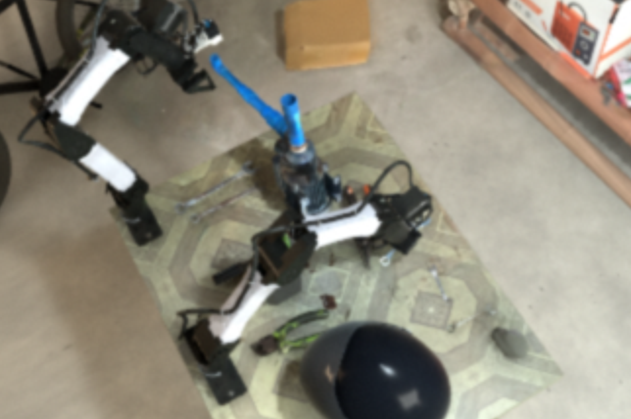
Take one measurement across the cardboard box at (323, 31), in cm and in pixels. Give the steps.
Actual size ≈ 36.1 cm
Endpoints: (286, 36), (370, 26)
Size in the image = √((370 − 286)² + (36 − 26)²) = 85 px
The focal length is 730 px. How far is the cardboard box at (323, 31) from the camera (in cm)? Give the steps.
Depth = focal length × actual size ÷ size in the image = 730 × 36.1 ÷ 85 = 310.0 cm
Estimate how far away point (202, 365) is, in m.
1.57
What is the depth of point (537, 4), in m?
2.57
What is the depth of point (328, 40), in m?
3.08
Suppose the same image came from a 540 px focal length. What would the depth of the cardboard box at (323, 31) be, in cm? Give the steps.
Depth = focal length × actual size ÷ size in the image = 540 × 36.1 ÷ 85 = 229.3 cm
